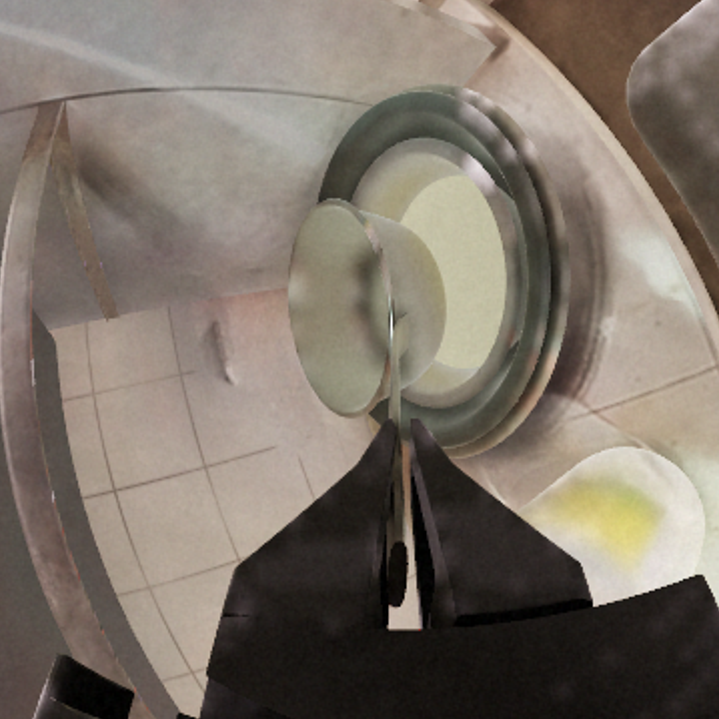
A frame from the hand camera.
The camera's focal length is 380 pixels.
[INFO] the silver long handled ladle seen at column 385, row 339 observed depth (mm): 393
[INFO] Euclidean distance the silver long handled ladle seen at column 385, row 339 to the surface at column 617, row 579 (mm): 304
[INFO] Euclidean the surface at column 649, row 97–the surface at column 243, row 717 (mm): 267
[INFO] estimated depth of the surface at column 481, row 639 (mm): 35
[INFO] the surface at column 313, row 289 camera depth (mm): 398
[INFO] the surface at column 481, row 639 to the surface at column 447, row 429 straight line (mm): 284
[INFO] Euclidean the surface at column 339, row 399–the surface at column 313, row 289 (mm): 123
[INFO] depth reading for the surface at column 243, row 717 (mm): 55
